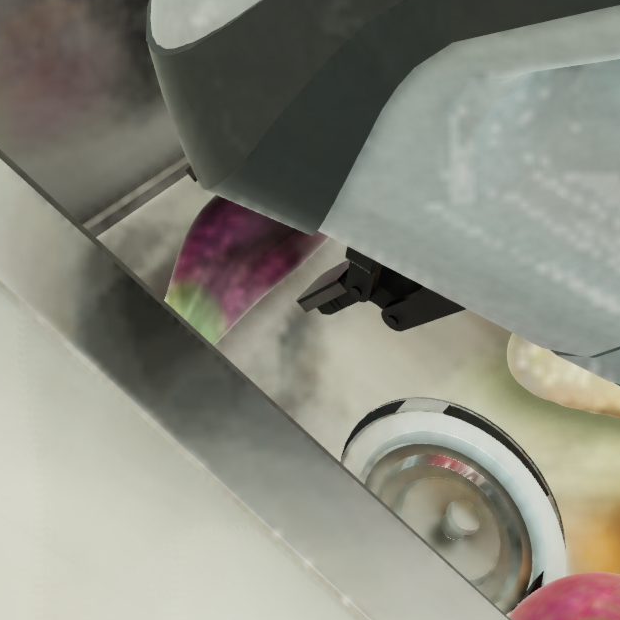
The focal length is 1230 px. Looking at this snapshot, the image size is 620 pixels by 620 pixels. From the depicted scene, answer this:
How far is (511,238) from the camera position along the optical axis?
22.6cm

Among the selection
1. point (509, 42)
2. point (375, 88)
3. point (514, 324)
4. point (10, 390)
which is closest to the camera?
point (509, 42)

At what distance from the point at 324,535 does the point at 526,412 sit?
0.346 m

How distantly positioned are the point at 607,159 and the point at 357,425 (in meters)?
0.317

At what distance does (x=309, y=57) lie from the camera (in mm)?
196

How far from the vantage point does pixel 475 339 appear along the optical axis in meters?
0.581

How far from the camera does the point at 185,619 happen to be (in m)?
0.215

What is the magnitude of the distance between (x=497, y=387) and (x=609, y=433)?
6.1 cm

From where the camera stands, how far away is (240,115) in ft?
0.699

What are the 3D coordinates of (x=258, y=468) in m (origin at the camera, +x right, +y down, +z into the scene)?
(-0.010, 0.031, 0.238)

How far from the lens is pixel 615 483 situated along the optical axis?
0.565 meters

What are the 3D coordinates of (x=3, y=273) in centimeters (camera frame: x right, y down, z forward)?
(-6.0, -0.7, 24.0)

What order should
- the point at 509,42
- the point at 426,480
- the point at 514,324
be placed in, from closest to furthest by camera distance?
1. the point at 509,42
2. the point at 514,324
3. the point at 426,480

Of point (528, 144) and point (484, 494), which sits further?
point (484, 494)

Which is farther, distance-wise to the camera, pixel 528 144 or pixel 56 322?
pixel 56 322

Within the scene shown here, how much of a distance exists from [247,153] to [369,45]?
1.44 inches

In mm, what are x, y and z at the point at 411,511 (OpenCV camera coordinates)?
(42, 84, 513)

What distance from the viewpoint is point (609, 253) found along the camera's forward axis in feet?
0.749

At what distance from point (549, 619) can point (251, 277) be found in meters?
0.176

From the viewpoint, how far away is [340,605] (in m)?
0.230

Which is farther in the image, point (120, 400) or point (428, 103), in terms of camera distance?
point (120, 400)

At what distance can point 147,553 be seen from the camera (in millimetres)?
219

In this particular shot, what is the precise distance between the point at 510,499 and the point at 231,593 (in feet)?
1.108
